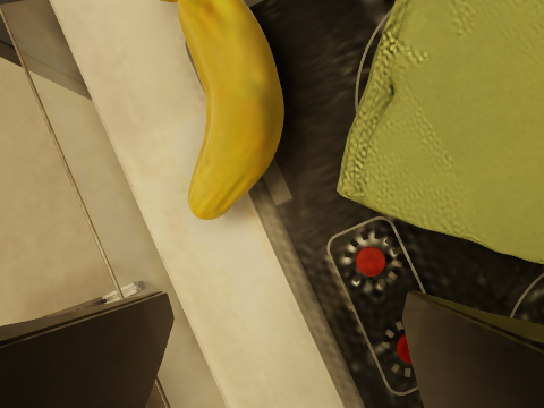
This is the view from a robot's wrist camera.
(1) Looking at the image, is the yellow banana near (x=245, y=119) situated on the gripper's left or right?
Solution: left
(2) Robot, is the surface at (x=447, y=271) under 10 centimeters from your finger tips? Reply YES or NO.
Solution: YES.
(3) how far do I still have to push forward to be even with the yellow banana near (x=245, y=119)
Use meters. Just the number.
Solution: 0.057
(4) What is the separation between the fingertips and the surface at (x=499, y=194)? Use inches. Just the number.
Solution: 3.7
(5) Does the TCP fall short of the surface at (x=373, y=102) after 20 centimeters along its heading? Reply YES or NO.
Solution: NO.
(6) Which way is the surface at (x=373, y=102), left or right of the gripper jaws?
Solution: right
